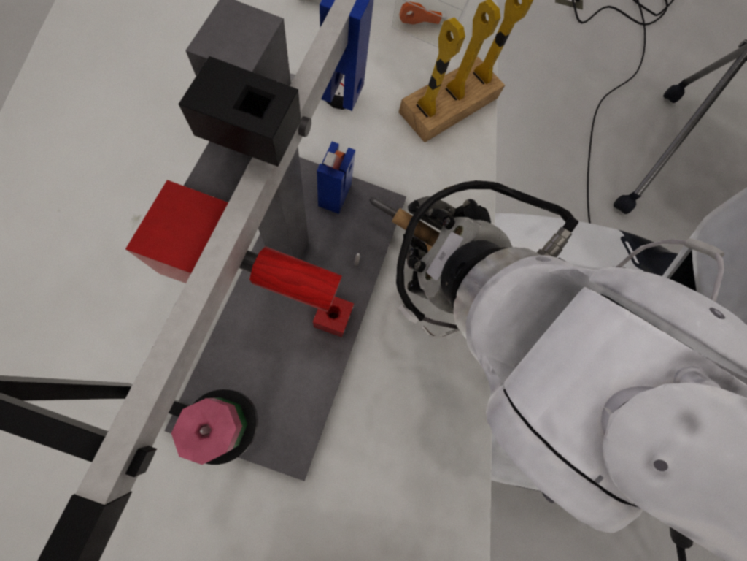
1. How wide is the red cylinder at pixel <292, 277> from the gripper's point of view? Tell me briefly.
I'd estimate 2.1cm.
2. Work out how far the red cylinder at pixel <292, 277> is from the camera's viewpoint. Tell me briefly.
19.5cm from the camera.
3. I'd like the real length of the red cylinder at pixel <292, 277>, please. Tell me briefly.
Roughly 5.2cm.
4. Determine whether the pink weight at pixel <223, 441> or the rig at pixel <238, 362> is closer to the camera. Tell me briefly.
It's the pink weight.
